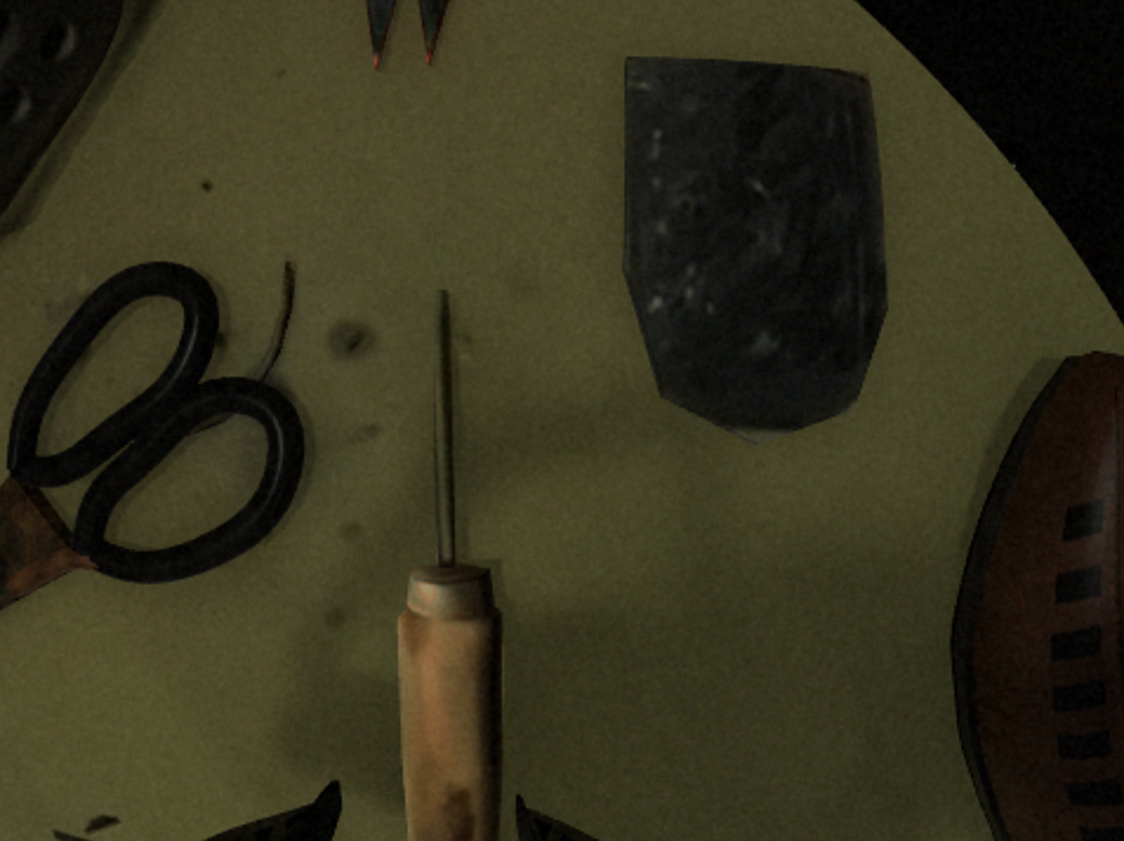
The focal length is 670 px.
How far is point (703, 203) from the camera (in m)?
0.144
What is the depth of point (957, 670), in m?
0.137
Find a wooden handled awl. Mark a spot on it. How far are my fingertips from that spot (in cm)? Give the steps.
Where the fingertips would meet: pixel (425, 803), depth ≈ 11.7 cm
Wooden handled awl: pixel (465, 818), depth ≈ 13.4 cm
Forward = object depth - fingertip depth = 13.4 - 11.7 = 1.7 cm
Right of the fingertips ≈ 0.8 cm
Down from the fingertips ≈ 1.6 cm
Total distance = √(forward² + right² + down²) = √(1.7² + 0.8² + 1.6²) = 2.5 cm
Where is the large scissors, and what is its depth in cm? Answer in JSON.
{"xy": [36, 538], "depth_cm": 15.6}
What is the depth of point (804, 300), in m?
0.142
